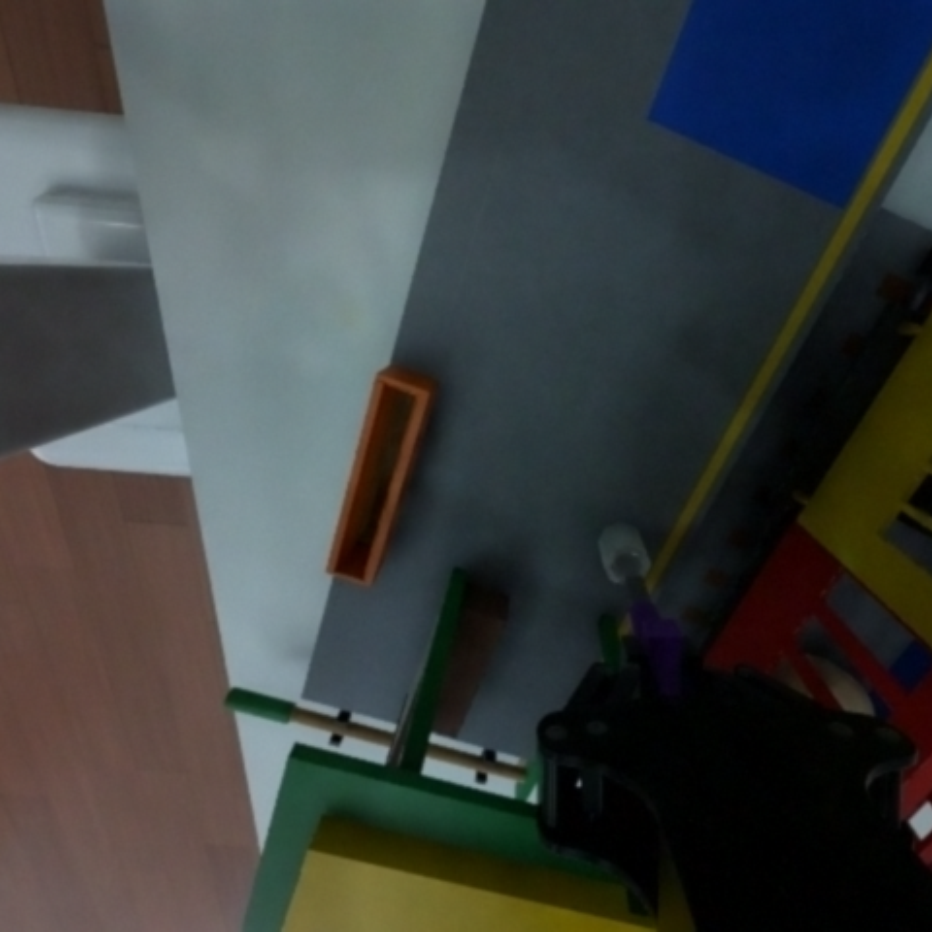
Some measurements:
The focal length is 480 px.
Prompt: What's the straight-line gap from fingertip to the broom near (263,705)?
Response: roughly 10.8 inches

